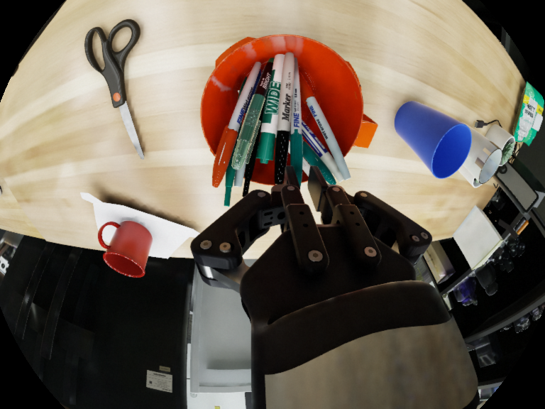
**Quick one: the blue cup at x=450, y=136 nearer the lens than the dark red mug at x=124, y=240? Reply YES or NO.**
YES

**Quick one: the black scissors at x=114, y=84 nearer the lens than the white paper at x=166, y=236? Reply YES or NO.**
YES

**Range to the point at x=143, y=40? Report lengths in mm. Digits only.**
135

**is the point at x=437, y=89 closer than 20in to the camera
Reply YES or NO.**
YES

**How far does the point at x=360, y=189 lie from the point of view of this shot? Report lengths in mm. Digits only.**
319

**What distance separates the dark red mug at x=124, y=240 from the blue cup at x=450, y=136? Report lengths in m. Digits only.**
0.528

